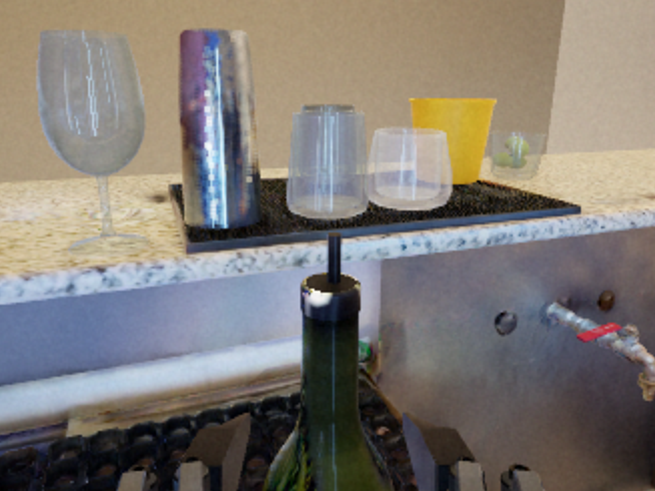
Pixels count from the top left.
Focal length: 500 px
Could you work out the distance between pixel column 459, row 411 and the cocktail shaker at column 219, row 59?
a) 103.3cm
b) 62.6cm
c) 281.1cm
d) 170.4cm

b)

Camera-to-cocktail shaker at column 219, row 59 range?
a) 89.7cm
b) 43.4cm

b)

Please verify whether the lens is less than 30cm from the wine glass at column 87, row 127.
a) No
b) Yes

a)

